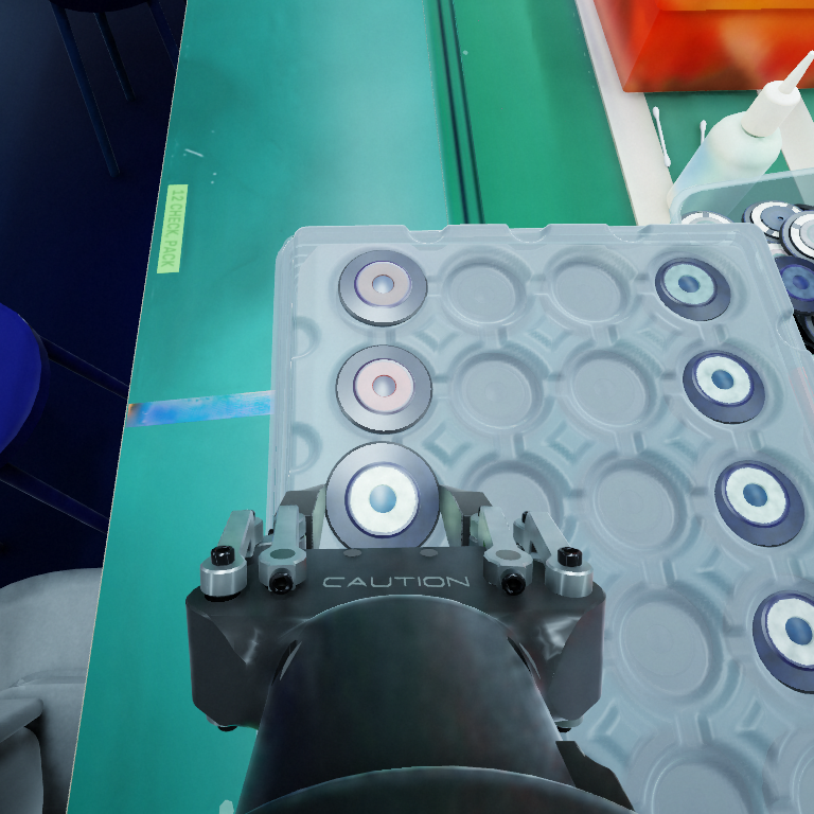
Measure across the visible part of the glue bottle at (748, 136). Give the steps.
Actual span ≈ 4.9 cm
Opposite edges: (731, 115), (770, 165)
Span in the image = √((770 - 731)² + (165 - 115)²) = 63 px
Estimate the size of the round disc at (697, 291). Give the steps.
Actual span ≈ 4.3 cm
Opposite edges: (657, 271), (727, 306)
Span in the image = √((727 - 657)² + (306 - 271)²) = 78 px
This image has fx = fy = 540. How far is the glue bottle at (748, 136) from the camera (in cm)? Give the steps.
Depth = focal length × actual span / span in the image = 540 × 4.9 / 63 = 42.0 cm
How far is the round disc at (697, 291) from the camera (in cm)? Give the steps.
Depth = focal length × actual span / span in the image = 540 × 4.3 / 78 = 29.8 cm
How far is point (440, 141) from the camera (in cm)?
51.5
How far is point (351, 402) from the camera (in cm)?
27.3
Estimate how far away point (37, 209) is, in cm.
145.5
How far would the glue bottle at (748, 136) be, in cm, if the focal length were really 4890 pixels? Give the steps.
Depth = focal length × actual span / span in the image = 4890 × 4.9 / 63 = 380.3 cm
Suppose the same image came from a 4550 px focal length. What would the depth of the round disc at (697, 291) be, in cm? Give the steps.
Depth = focal length × actual span / span in the image = 4550 × 4.3 / 78 = 250.8 cm
